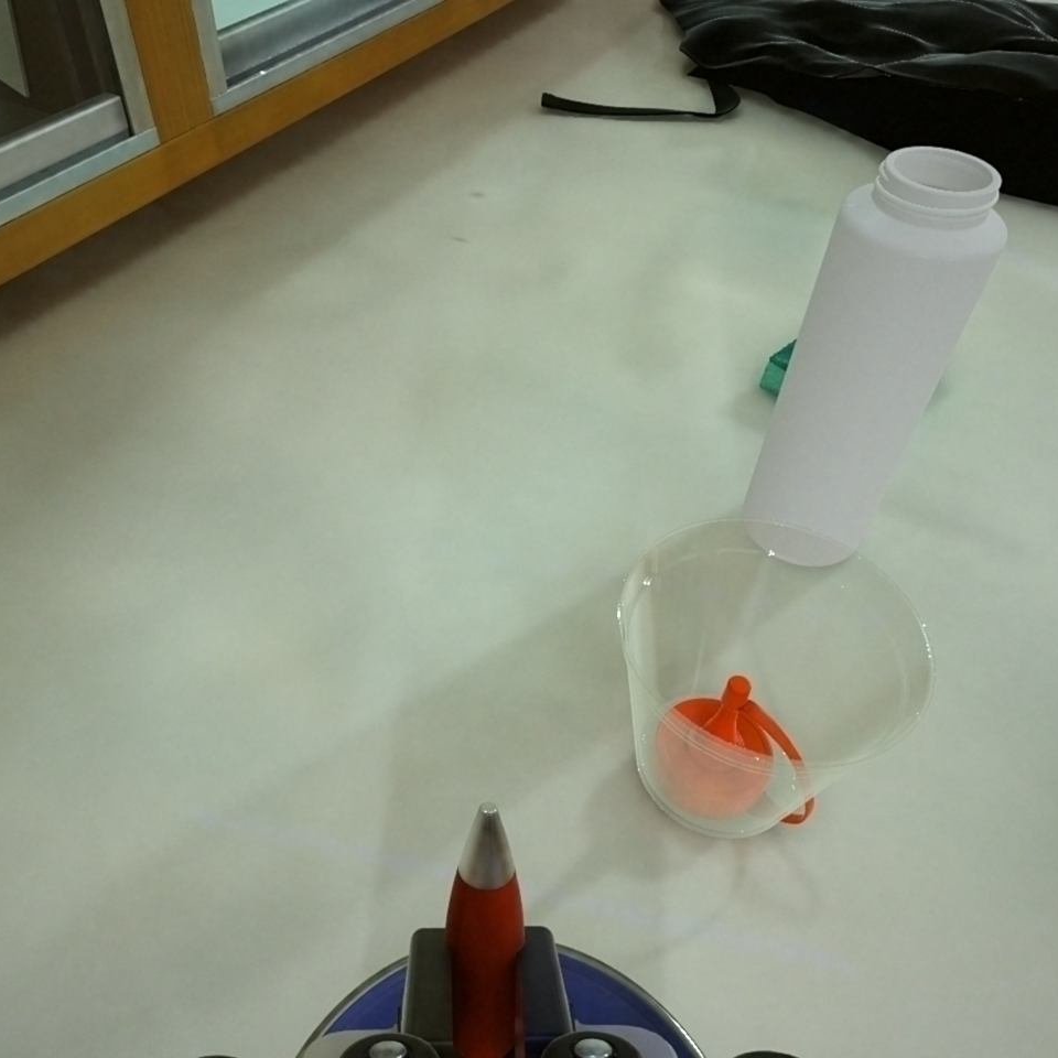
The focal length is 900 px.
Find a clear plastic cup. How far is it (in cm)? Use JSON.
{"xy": [709, 587], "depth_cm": 31.2}
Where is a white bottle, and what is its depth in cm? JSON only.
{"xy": [875, 395], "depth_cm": 32.2}
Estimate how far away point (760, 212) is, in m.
0.62
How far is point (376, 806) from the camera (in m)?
0.31
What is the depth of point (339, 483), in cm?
42.5
